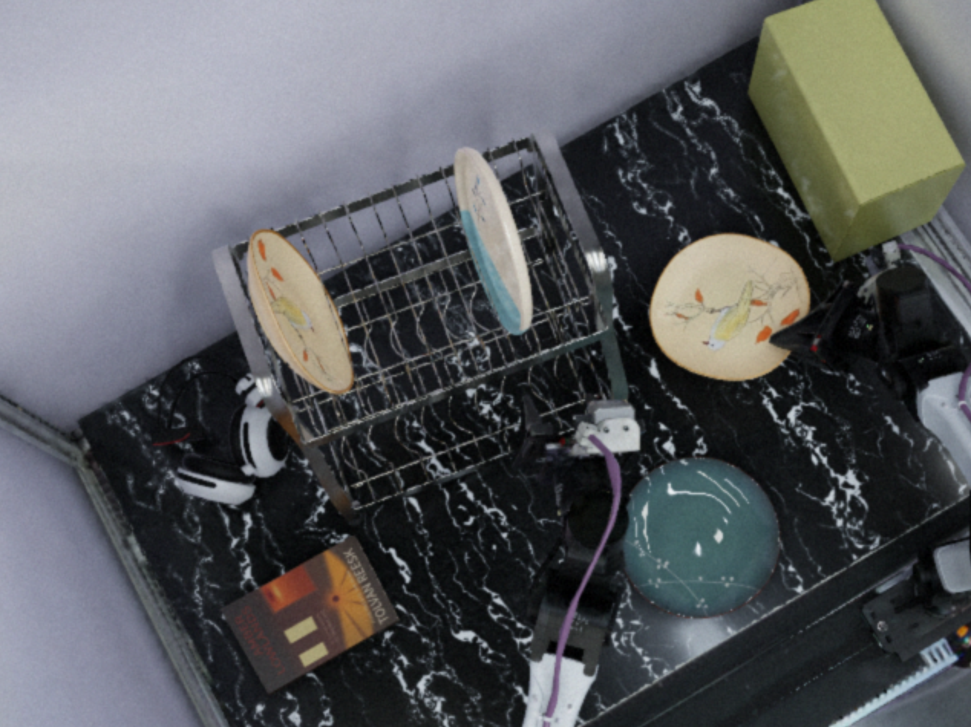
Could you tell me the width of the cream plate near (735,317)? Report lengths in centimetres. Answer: 17 centimetres wide.
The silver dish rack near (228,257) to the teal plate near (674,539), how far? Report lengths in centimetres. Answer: Roughly 69 centimetres in a straight line.
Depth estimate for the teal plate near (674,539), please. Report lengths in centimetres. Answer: Its depth is about 189 centimetres.
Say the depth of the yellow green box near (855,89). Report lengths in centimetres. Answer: Around 183 centimetres.
